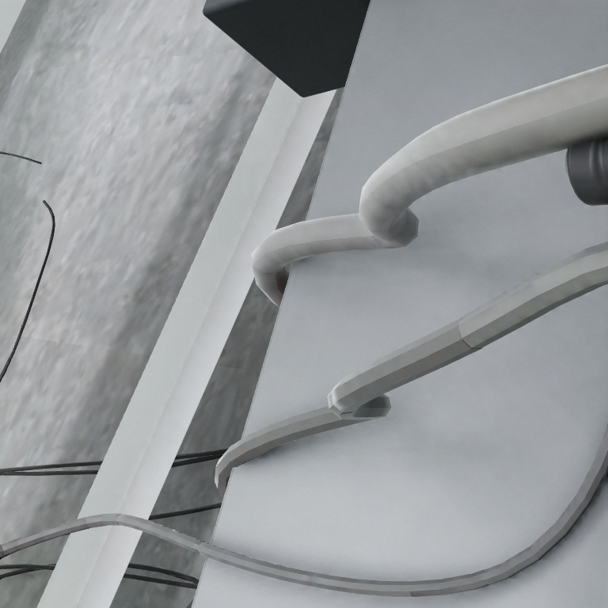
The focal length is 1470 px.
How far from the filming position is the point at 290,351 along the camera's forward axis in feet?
1.27

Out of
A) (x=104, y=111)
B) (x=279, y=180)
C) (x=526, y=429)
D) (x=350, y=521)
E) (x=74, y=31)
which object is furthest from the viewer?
(x=74, y=31)

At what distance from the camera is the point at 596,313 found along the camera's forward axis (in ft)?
1.06

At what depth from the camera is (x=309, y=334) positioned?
0.38m

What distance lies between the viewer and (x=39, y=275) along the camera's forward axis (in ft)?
6.74

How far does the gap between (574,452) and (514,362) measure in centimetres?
3.0

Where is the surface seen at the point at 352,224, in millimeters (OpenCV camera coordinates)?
(12, -20, 362)

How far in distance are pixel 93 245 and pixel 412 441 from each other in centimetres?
169.6

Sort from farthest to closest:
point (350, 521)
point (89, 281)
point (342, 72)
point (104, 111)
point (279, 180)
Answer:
point (104, 111) → point (89, 281) → point (279, 180) → point (342, 72) → point (350, 521)

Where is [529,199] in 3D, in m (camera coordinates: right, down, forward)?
(0.054, -0.025, 0.353)

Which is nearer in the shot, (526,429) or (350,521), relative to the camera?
(526,429)

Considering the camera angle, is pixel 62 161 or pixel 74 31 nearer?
pixel 62 161

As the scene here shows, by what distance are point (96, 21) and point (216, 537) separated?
6.661 ft

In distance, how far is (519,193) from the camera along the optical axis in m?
0.36

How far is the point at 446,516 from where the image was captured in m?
0.32

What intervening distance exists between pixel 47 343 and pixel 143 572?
462mm

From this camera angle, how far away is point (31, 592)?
1.73 meters

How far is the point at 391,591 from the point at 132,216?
1.68 meters

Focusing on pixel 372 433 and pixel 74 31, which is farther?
pixel 74 31

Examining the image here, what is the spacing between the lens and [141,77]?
7.001 ft

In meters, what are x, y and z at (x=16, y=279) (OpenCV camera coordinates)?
(-0.411, -0.034, 2.103)

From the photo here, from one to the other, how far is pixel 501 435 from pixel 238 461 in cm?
8.0

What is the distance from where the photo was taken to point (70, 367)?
190.0 centimetres
